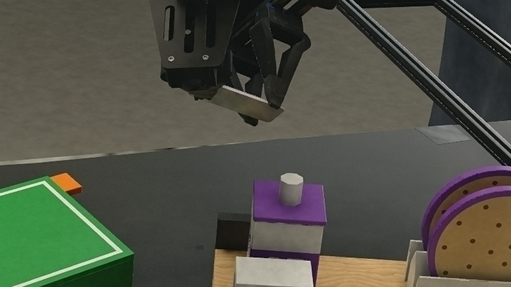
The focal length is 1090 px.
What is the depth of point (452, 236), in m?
0.798
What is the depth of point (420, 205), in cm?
121.9
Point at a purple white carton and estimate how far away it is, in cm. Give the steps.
Pixel: (308, 207)
Opposite edges: (253, 195), (324, 200)
Size in pixels = √((324 - 253)² + (200 - 195)²) = 71 px
Physical size ≈ 5.2 cm
Depth = focal length · physical size / size in pixels = 1090 · 5.2 / 71 = 79.8 cm
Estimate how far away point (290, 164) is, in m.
1.272
